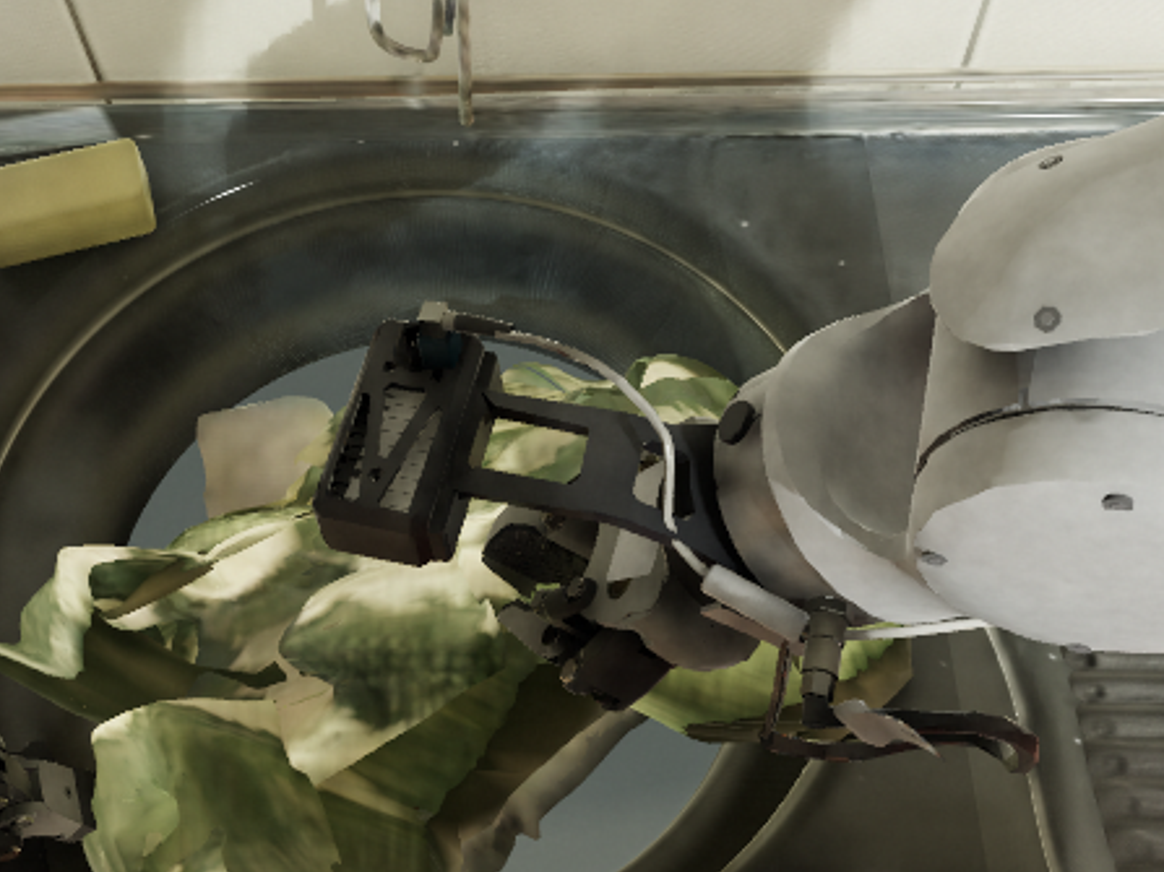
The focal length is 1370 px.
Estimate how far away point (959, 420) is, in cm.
29.0
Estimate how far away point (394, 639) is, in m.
0.512
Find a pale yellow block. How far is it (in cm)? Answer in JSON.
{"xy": [9, 232], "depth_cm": 72.4}
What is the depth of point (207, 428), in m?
0.809
